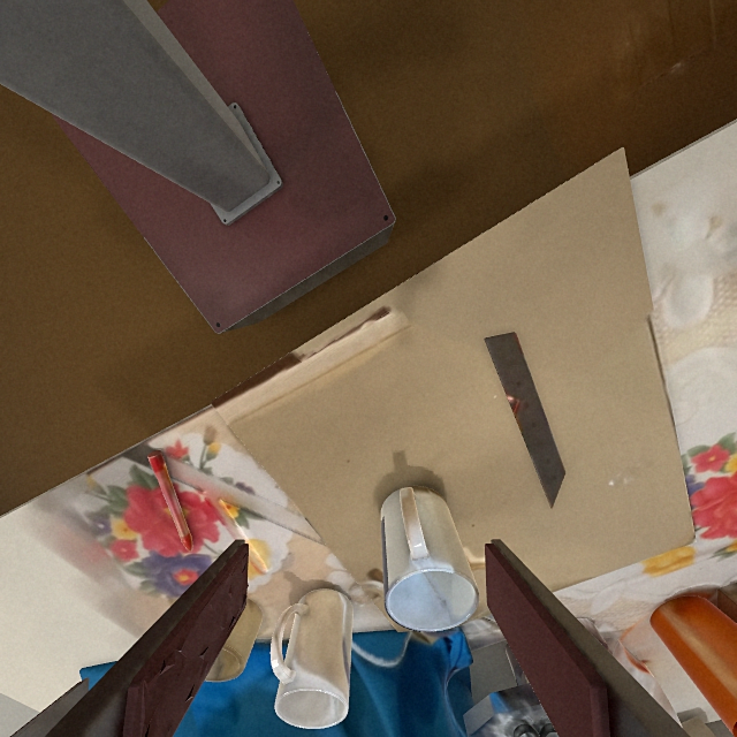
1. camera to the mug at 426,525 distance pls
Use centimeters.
Around 23.4 centimeters.
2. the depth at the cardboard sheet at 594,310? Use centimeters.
Around 22.9 centimeters.
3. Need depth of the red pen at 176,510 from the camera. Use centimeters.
Around 29.4 centimeters.
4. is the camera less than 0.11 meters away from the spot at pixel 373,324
Nope.
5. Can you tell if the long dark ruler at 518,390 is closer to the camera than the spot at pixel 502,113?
Yep.
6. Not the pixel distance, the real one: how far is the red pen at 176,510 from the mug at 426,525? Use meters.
Around 0.295 meters.
